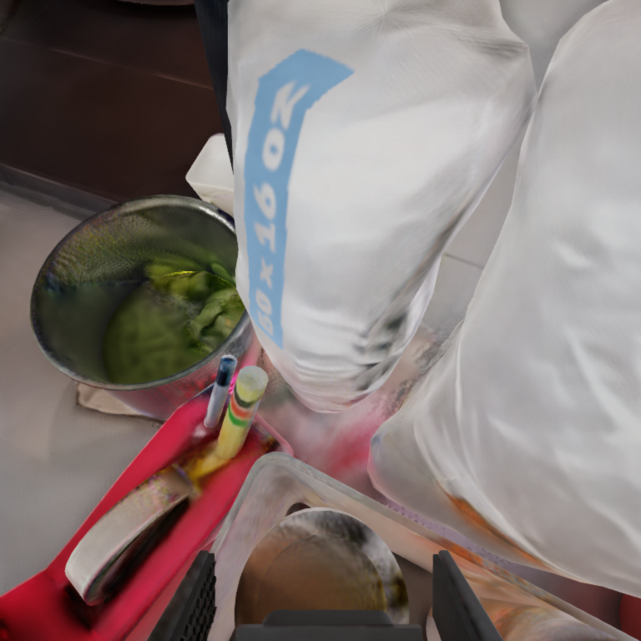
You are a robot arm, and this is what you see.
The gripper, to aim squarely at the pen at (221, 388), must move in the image up.
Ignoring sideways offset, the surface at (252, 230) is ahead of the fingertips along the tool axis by 0.014 metres.
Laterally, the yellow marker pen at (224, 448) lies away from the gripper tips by 0.056 metres left.
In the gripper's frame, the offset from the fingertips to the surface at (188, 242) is 0.114 metres left, 0.161 metres up and 0.203 metres forward.
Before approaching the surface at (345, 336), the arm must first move 0.010 metres right and 0.093 metres up.
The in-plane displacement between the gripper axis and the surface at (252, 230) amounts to 0.029 metres left and 0.137 metres up.
